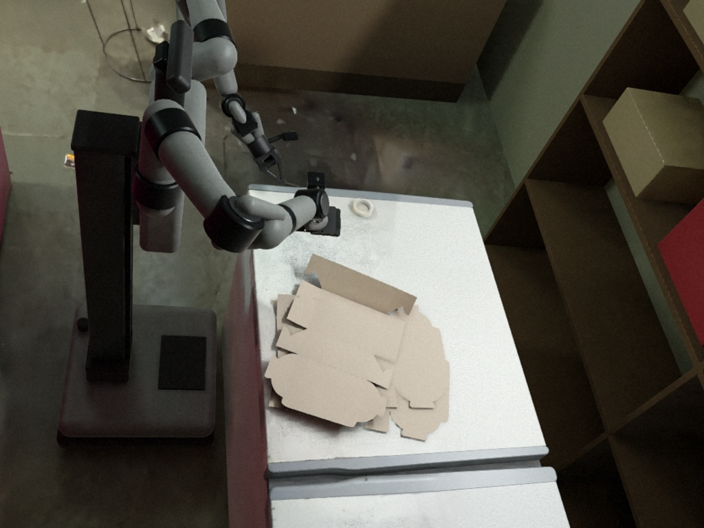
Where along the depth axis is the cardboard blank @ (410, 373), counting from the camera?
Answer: around 1.74 metres
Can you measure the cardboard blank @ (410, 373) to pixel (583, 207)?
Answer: around 1.33 metres
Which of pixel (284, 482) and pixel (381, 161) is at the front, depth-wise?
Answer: pixel (284, 482)
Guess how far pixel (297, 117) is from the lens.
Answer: around 3.45 metres
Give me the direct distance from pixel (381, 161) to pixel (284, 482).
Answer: around 2.15 metres
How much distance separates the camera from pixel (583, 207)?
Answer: around 2.71 metres
